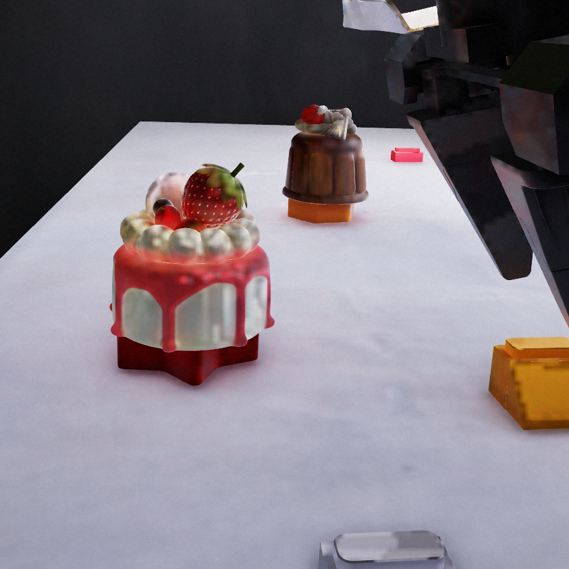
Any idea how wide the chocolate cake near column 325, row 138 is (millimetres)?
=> Close to 55 mm.
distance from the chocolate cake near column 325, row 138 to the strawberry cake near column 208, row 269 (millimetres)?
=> approx 266 mm
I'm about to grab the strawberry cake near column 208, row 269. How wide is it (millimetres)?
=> 61 mm or so.
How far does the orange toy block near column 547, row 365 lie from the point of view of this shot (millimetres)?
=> About 279 mm from the camera.
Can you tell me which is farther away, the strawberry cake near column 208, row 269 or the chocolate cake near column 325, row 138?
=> Probably the chocolate cake.
